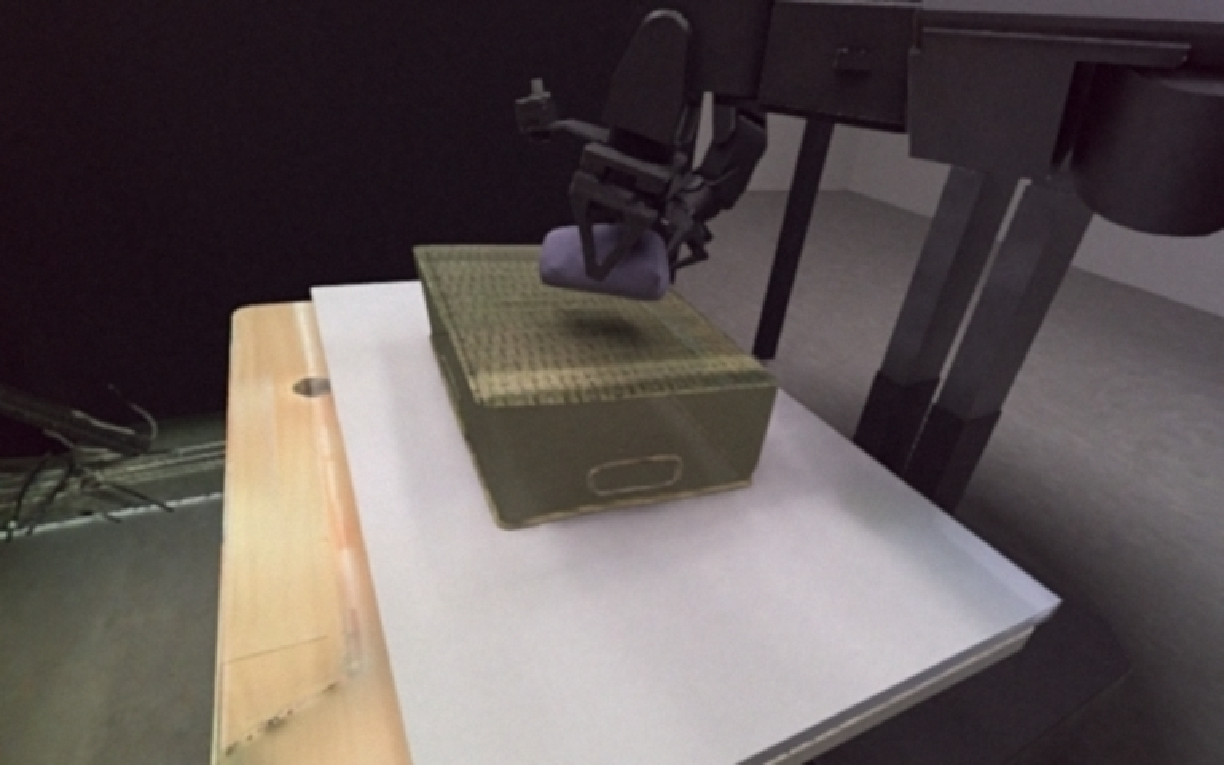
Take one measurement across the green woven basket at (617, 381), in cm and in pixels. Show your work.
True size ≈ 28.2 cm
Edge pixels: (446, 392), (732, 340)
Size in pixels = √((732 − 446)² + (392 − 340)²) = 291 px
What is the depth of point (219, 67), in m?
1.283
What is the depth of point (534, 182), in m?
1.704
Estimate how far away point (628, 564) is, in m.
0.499
